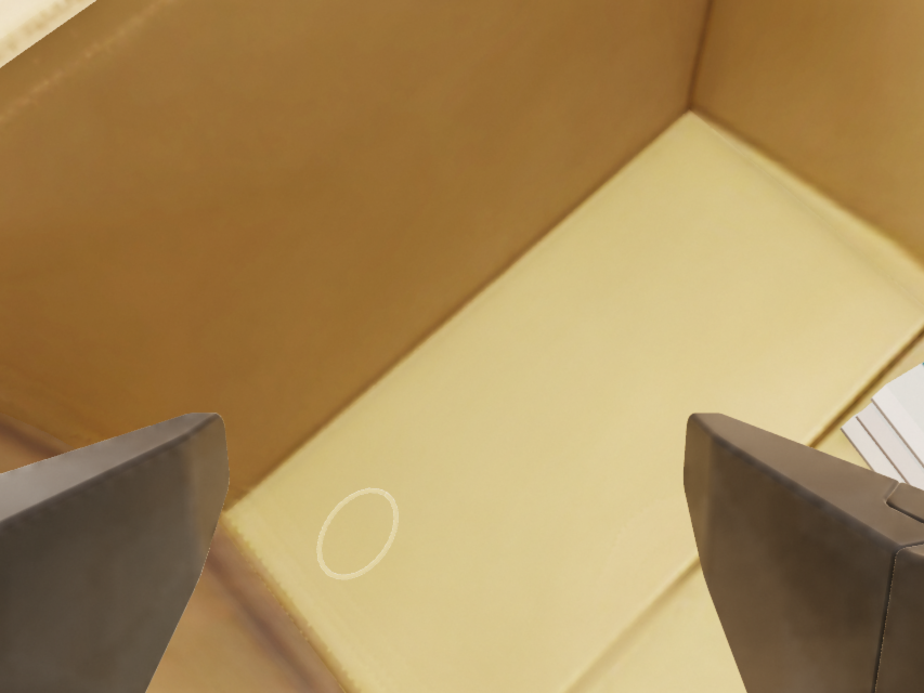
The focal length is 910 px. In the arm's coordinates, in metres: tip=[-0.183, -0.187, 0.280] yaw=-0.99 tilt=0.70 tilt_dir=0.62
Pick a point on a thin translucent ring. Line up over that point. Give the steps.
Thin translucent ring: pixel (395, 522)
Where the gripper would land: (504, 635)
Offset right in the image: about -0.046 m
Offset up in the image: about 0.046 m
Image right, in the arm's axes = (cos(yaw), sin(yaw)) = (cos(-0.99), sin(-0.99)) = (0.549, -0.836)
Image up, in the arm's axes = (-sin(yaw), cos(yaw)) = (0.836, 0.549)
Move = offset right * image right + offset up * image up = -0.046 * (0.549, -0.836) + 0.046 * (0.836, 0.549) = (0.013, 0.064) m
Target = tip + move = (-0.183, -0.187) + (0.013, 0.064) = (-0.170, -0.123) m
Distance to move = sqrt(0.013^2 + 0.064^2) = 0.065 m
Lined up to begin with (within 0.02 m)? 0.065 >= 0.02, so no
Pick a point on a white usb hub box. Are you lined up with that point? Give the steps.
White usb hub box: pixel (882, 467)
Where the gripper would land: (504, 635)
Offset right in the image: about 0.158 m
Offset up in the image: about 0.066 m
Image right, in the arm's axes = (cos(yaw), sin(yaw)) = (cos(-0.99), sin(-0.99)) = (0.549, -0.836)
Image up, in the arm's axes = (-sin(yaw), cos(yaw)) = (0.836, 0.549)
Move = offset right * image right + offset up * image up = 0.158 * (0.549, -0.836) + 0.066 * (0.836, 0.549) = (0.142, -0.096) m
Target = tip + move = (-0.183, -0.187) + (0.142, -0.096) = (-0.041, -0.283) m
Distance to move = sqrt(0.142^2 + (-0.096)^2) = 0.171 m
Lined up (within 0.02 m)? 0.171 >= 0.02, so no
